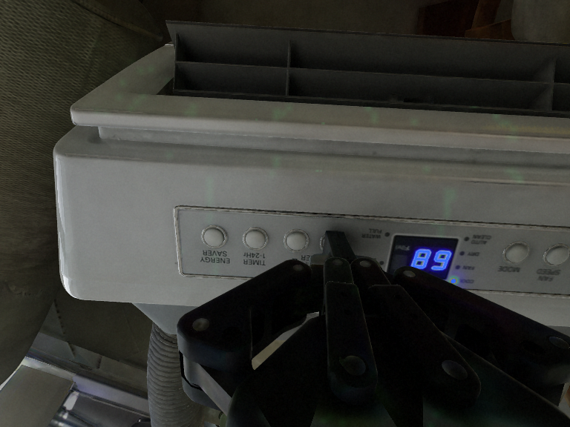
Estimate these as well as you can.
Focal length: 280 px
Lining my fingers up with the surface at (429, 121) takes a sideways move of 5.6 cm right.
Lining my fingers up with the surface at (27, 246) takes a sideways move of 38.6 cm left.
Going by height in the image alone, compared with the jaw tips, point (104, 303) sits lower.
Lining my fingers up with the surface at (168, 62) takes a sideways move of 12.5 cm left.
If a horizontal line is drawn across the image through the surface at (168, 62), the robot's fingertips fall below it.
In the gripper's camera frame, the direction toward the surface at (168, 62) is up.
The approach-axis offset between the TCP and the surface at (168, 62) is 9.8 cm.
